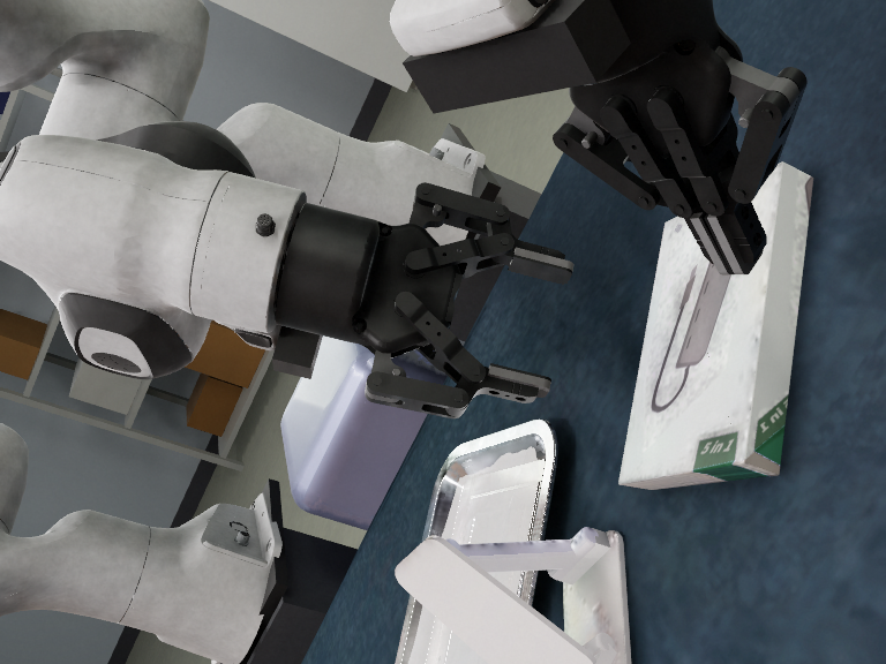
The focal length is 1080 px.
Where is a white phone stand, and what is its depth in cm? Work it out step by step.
Location: (441, 573)
Endpoints: (423, 605), (627, 594)
Span in pixels = sqrt((627 - 423)^2 + (605 - 594)^2) = 204 px
Actual span ≈ 11.8 cm
Depth = focal length * actual span / span in pixels = 1080 * 11.8 / 204 = 62.5 cm
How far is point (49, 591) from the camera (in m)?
1.131
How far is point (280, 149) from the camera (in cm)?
98.3
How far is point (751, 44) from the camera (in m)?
0.702
